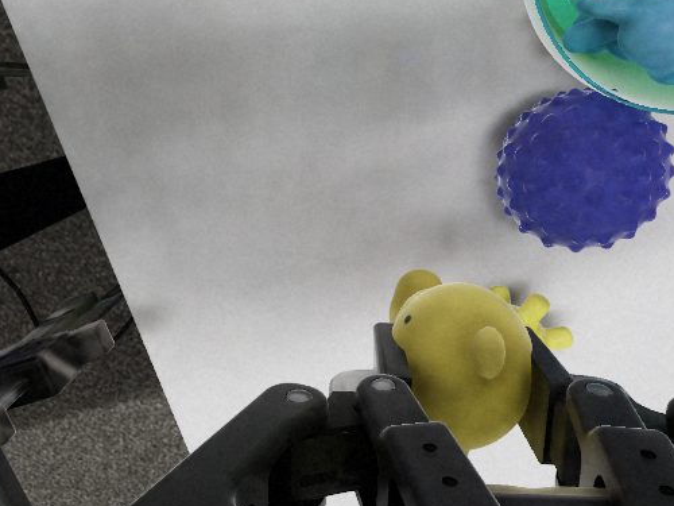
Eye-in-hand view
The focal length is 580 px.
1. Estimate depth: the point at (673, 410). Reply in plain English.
The point at (673, 410) is at a depth of 12.1 cm.
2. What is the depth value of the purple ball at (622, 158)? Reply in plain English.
The estimated depth of the purple ball at (622, 158) from the camera is 27.5 cm.
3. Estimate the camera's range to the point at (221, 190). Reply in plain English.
The camera's distance to the point at (221, 190) comes out to 36.3 cm.
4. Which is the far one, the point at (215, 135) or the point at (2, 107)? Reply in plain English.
When the point at (215, 135) and the point at (2, 107) are compared by camera distance, the farther is the point at (2, 107).
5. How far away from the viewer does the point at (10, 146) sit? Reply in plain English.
Measured from the camera, the point at (10, 146) is 98.5 cm away.
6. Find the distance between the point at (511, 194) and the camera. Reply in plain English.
The point at (511, 194) has a depth from the camera of 30.8 cm.
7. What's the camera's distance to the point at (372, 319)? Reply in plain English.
In camera coordinates, the point at (372, 319) has a depth of 38.7 cm.
